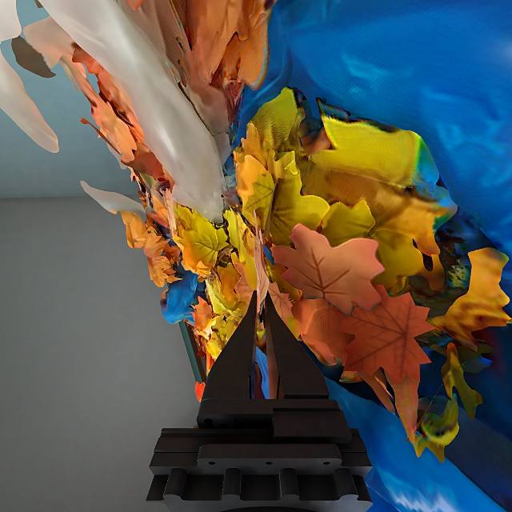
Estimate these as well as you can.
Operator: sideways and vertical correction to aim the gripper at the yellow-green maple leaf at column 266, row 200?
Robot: Right: 5 millimeters / up: 76 millimeters.
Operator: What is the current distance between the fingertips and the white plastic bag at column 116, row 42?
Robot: 231 millimeters.
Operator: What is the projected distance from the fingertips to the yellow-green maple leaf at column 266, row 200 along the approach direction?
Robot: 40 millimeters.
